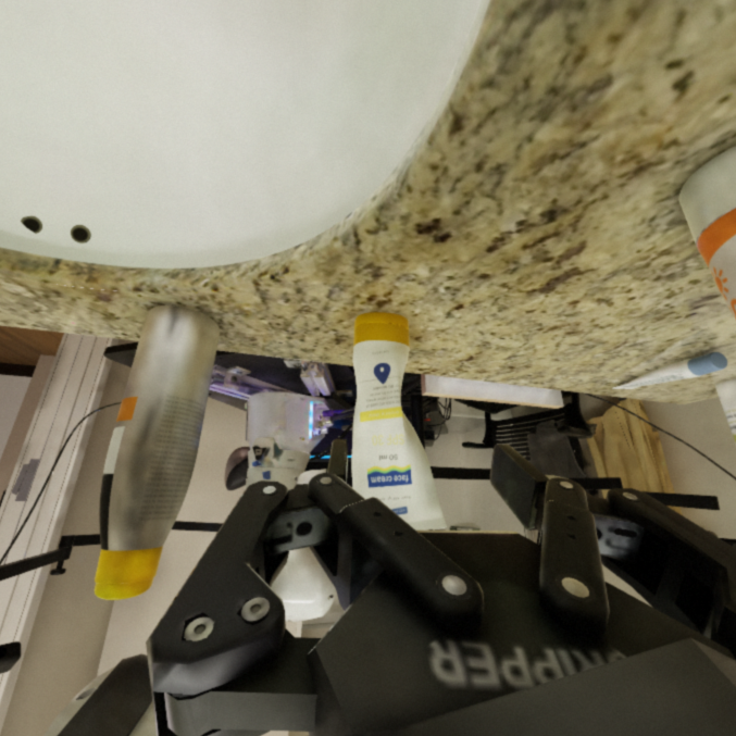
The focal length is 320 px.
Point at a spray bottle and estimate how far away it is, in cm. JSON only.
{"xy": [141, 438], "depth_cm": 20.8}
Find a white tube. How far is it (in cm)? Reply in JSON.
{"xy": [382, 476], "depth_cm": 21.9}
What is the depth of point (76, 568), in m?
1.09
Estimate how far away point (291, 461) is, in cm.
60.4
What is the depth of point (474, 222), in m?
0.17
